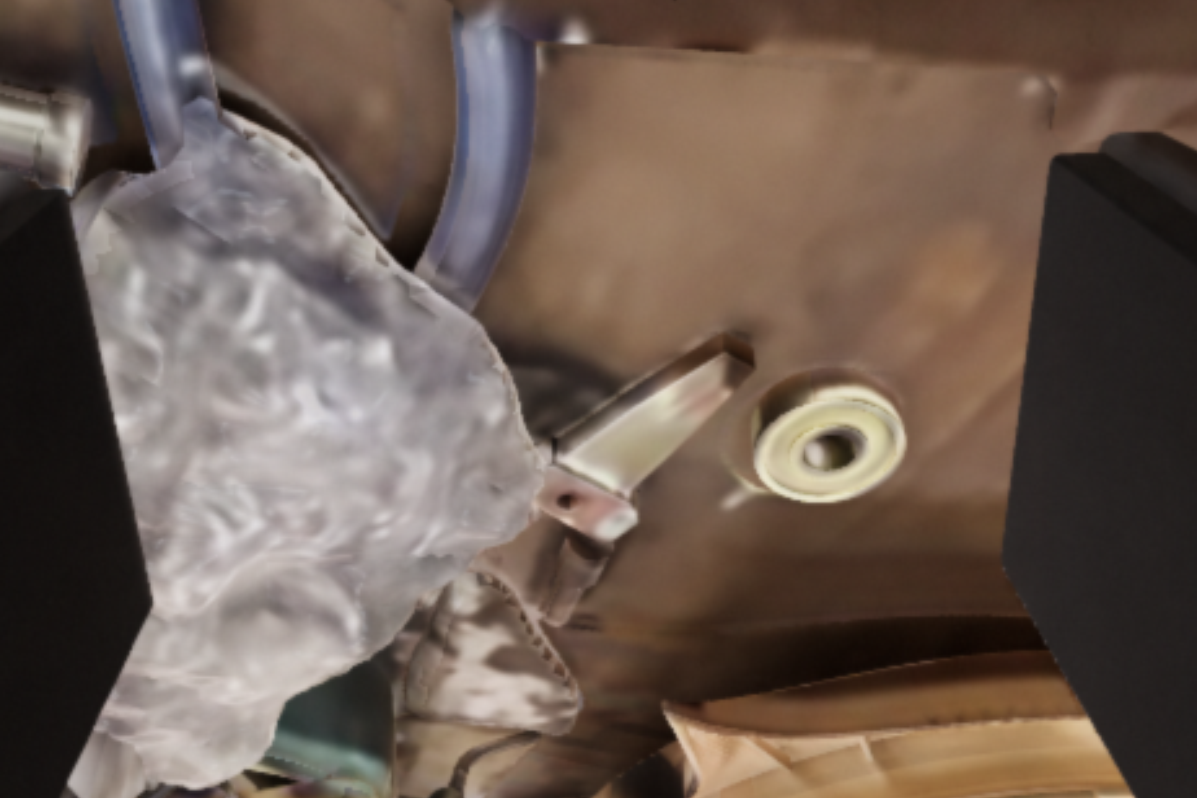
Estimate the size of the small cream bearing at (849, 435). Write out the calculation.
Real size: about 3.2 cm
Opposite edges: (752, 435), (903, 435)
Apparent size = 903 - 752 = 151 px
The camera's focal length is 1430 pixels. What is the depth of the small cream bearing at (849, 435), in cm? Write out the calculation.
Depth = focal length * real size / apparent size = 1430 * 3.2 / 151 = 30.3 cm
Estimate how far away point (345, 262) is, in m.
0.26
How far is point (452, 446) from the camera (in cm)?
28.0
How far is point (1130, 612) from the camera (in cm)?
7.6
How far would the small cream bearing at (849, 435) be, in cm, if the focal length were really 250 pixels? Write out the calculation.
Depth = focal length * real size / apparent size = 250 * 3.2 / 151 = 5.3 cm
